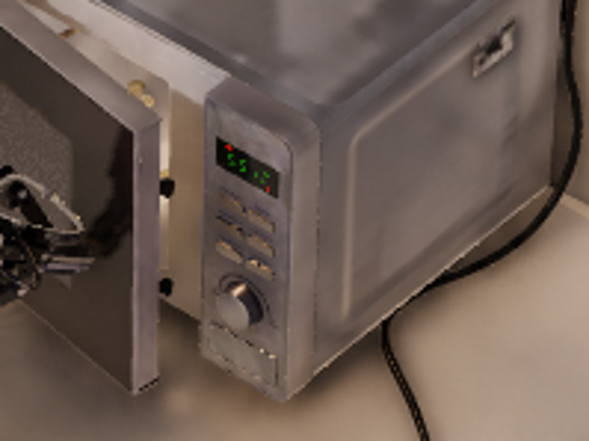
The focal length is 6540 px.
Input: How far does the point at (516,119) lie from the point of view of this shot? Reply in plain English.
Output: The point at (516,119) sits 15.1 feet from the camera.
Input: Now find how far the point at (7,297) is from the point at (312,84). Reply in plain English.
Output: The vector from the point at (312,84) to the point at (7,297) has a length of 0.8 feet.
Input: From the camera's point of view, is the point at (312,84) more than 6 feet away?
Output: yes
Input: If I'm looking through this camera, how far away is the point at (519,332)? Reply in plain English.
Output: The depth of the point at (519,332) is 15.2 feet.
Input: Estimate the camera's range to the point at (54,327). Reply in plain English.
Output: The point at (54,327) sits 15.0 feet from the camera.
